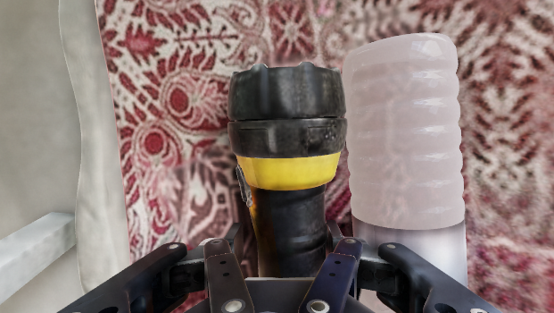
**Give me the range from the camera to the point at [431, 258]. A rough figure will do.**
12cm

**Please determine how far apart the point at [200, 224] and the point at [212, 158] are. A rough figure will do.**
4cm

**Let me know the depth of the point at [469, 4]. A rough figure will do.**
14cm

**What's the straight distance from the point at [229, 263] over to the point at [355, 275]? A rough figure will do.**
5cm

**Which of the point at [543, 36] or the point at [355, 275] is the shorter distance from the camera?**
the point at [355, 275]

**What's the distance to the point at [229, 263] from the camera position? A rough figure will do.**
10cm

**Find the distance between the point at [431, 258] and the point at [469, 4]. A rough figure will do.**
15cm

